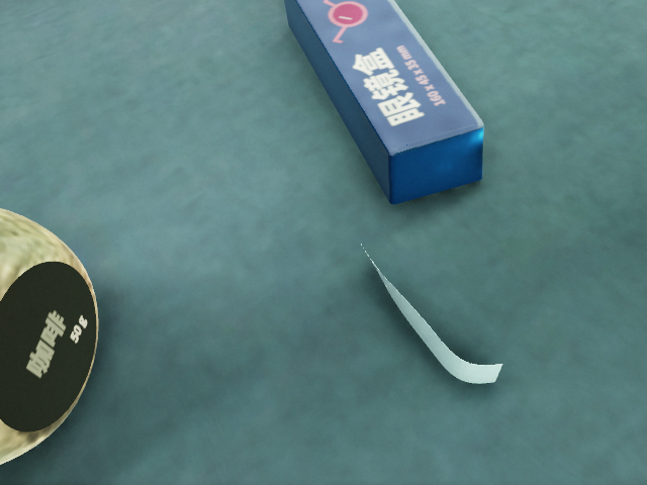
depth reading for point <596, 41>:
12 in
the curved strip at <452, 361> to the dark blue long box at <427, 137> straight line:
4 in
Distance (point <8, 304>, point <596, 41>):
12 in
